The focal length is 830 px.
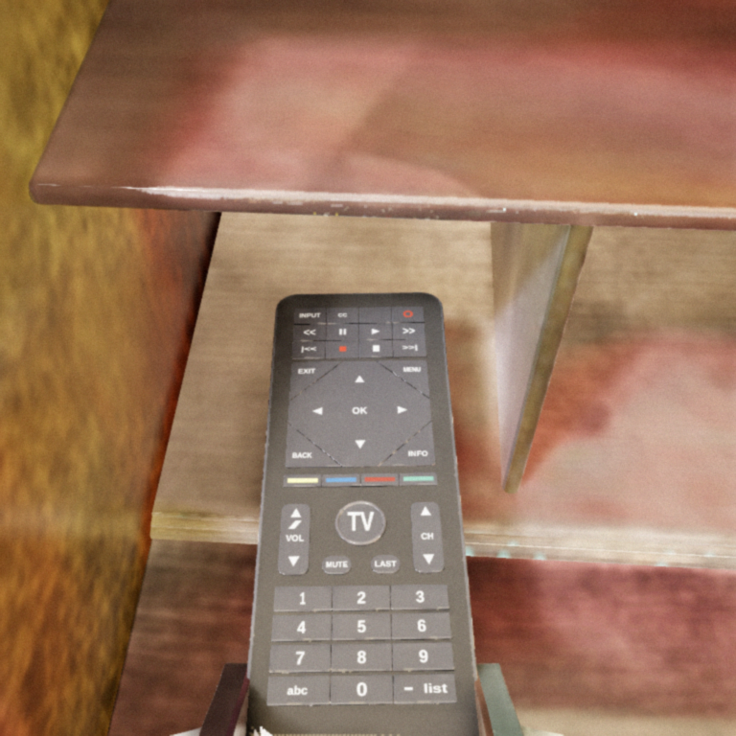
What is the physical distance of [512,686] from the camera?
0.815 feet

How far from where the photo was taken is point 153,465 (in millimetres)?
286

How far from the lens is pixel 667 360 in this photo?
1.028 ft

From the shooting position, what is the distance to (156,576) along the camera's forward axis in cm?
27.0

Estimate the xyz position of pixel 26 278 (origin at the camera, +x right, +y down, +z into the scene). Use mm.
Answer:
(-76, -20, 183)

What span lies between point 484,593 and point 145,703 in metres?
0.109

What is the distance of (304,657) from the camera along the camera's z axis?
187 mm

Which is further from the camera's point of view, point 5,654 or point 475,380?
point 475,380

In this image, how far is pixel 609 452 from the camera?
0.951 feet

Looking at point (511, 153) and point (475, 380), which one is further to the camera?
point (475, 380)

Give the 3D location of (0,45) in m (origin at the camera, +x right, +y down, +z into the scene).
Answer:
(-0.074, -0.065, 0.167)

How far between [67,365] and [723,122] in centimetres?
16.8

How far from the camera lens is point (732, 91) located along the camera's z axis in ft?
0.648

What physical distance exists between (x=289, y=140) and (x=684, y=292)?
0.681ft

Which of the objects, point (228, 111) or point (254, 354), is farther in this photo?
point (254, 354)

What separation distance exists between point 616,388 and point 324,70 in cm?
16.6

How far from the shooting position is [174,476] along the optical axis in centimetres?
28.6
